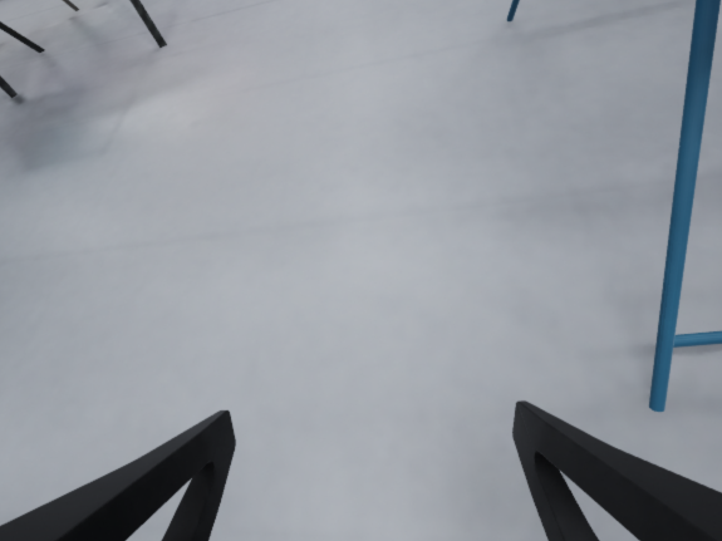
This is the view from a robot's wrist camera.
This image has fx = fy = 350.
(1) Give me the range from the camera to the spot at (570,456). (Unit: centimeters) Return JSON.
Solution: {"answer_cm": 7.8}
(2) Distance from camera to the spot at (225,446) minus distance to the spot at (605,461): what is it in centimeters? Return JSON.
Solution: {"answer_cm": 3.9}
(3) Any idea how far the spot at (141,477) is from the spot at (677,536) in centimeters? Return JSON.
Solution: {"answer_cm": 9.4}
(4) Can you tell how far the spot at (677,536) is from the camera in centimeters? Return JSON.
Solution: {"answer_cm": 5.2}
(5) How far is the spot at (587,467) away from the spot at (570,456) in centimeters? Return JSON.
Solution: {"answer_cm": 0.6}
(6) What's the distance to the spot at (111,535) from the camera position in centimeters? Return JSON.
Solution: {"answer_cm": 6.3}
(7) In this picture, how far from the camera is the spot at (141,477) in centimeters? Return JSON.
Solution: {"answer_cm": 7.1}
